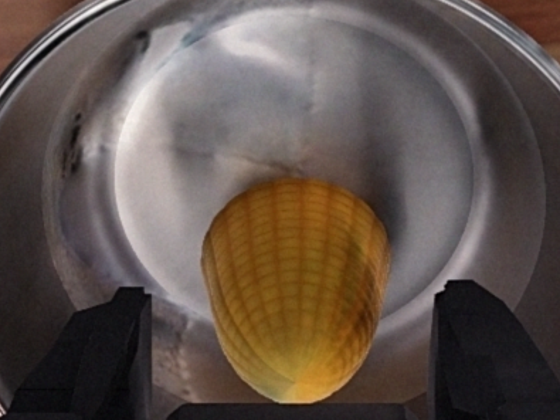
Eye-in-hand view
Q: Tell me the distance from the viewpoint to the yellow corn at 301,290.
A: 7.1 inches
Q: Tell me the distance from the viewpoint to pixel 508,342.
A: 6.2 inches
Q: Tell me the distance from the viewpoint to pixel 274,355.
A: 7.0 inches
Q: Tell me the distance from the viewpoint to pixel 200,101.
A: 7.8 inches
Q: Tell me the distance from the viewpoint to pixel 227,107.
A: 7.8 inches
